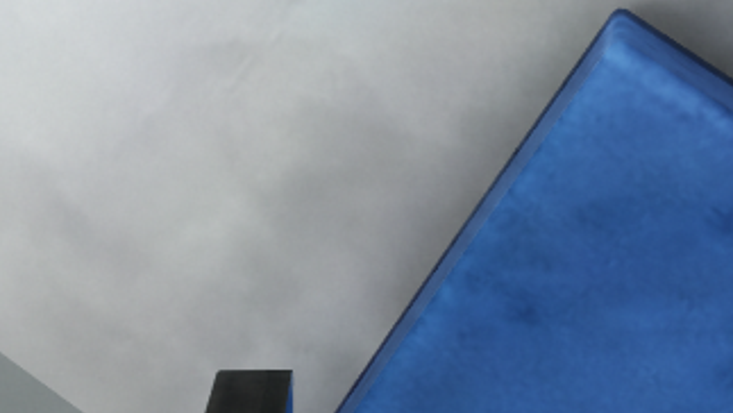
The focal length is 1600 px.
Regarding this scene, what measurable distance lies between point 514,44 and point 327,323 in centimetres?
4.5

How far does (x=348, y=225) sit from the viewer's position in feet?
0.68

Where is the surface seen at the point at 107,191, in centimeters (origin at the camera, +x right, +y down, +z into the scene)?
(-3.4, -0.2, 21.1)

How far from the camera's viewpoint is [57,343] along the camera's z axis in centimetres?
22.0

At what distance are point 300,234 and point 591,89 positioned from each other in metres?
0.05

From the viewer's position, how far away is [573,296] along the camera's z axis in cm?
18.4

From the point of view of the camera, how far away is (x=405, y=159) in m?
0.20

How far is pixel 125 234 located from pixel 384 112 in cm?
3.9

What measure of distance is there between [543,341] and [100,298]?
0.06 meters

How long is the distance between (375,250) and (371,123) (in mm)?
17

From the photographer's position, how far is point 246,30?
20.1 centimetres

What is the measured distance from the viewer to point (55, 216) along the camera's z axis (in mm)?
214

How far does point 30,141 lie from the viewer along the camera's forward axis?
21.1 centimetres

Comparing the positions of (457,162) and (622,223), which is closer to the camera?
(622,223)

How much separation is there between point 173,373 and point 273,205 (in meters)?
0.03

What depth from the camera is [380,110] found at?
0.20 m

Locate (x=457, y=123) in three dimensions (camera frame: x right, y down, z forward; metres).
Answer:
(0.011, -0.010, 0.201)

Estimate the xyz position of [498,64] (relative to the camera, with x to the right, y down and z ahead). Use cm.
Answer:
(1.6, -1.8, 19.7)

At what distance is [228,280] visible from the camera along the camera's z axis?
8.38 inches

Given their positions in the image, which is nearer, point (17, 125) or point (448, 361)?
point (448, 361)
